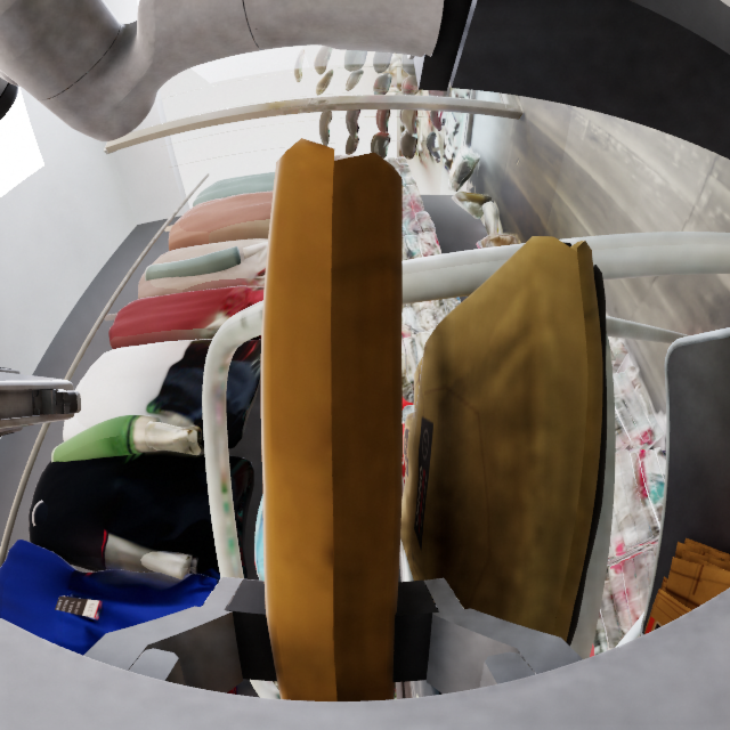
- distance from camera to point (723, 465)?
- 22.7 cm
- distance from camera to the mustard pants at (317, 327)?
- 5.2 cm
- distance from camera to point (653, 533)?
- 63.1 cm
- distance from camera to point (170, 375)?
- 102.8 cm
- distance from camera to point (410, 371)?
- 98.5 cm
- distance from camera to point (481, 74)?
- 23.9 cm
